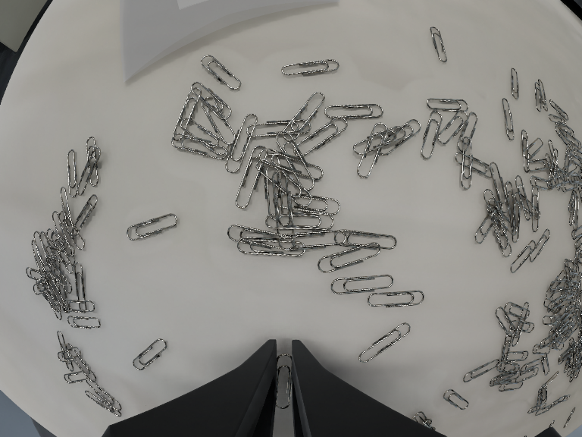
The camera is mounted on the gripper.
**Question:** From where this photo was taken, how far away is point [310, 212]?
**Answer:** 10.9 centimeters.

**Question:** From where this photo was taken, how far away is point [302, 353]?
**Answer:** 7.4 centimeters.

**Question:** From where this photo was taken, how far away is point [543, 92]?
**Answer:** 11.4 centimeters.

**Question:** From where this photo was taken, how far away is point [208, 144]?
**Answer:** 10.9 centimeters.

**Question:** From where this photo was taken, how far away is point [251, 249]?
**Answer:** 10.7 centimeters.

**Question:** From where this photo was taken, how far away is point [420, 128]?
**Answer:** 11.1 centimeters.

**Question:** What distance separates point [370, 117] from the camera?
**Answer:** 11.0 centimeters.

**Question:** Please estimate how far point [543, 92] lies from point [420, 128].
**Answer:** 13.6 centimeters.

